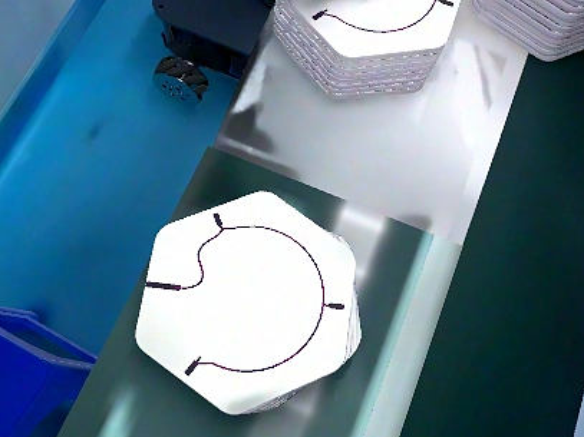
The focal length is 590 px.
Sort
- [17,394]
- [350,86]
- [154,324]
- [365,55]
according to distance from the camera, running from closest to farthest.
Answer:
[154,324]
[365,55]
[350,86]
[17,394]

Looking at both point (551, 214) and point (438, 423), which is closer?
point (438, 423)

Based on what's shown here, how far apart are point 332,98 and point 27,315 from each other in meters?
0.993

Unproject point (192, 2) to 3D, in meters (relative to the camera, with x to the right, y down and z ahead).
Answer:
(-0.242, -0.542, 1.557)

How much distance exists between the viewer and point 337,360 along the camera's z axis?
0.674 metres

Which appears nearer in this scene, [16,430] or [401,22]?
[401,22]

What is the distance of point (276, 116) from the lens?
0.857 metres

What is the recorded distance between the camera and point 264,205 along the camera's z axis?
0.739 metres

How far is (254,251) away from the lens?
0.719 m

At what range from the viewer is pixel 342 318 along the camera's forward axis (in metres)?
0.691

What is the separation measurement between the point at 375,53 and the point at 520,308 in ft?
1.276

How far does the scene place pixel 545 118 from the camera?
865mm

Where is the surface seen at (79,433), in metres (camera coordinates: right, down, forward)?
(-0.245, 0.252, 0.708)

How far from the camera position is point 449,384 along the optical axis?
0.728 m

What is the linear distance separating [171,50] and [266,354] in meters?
1.194

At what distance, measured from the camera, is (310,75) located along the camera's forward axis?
86.7 cm

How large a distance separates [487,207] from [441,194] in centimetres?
6.8

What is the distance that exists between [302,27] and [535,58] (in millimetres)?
375

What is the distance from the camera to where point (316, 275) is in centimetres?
70.9

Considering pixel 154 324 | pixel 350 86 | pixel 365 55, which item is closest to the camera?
pixel 154 324

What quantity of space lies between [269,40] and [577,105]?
476 millimetres

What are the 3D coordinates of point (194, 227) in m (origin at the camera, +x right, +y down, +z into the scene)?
(-0.115, 0.011, 0.729)

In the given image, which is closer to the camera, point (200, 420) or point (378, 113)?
point (200, 420)
